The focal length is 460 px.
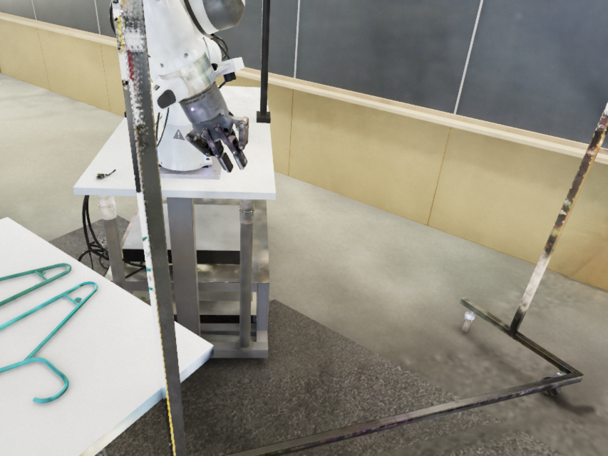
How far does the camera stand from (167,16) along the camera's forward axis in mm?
694

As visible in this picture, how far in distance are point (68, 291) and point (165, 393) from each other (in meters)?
0.358

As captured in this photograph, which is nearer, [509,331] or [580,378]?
[580,378]

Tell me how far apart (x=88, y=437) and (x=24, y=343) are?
26.2 cm

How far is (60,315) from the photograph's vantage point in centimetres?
89.8

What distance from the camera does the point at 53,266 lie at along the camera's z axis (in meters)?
1.018

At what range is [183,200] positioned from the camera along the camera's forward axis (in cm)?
143.7

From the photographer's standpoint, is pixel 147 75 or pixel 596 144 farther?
pixel 596 144

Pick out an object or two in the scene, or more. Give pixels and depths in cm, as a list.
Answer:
- clothes rack (135, 82): 49.0 cm

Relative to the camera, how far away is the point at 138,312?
0.922 meters

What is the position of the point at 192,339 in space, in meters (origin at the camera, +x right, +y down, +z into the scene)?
(-0.214, 0.212, 0.870)

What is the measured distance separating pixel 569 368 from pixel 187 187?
1.472 meters

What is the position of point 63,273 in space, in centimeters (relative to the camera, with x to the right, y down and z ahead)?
(-53.3, 10.0, 99.7)

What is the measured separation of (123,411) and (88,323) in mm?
235

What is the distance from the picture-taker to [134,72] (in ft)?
1.592

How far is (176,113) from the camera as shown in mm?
1349

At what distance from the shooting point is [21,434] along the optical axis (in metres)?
0.675

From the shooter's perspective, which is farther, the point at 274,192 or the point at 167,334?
the point at 274,192
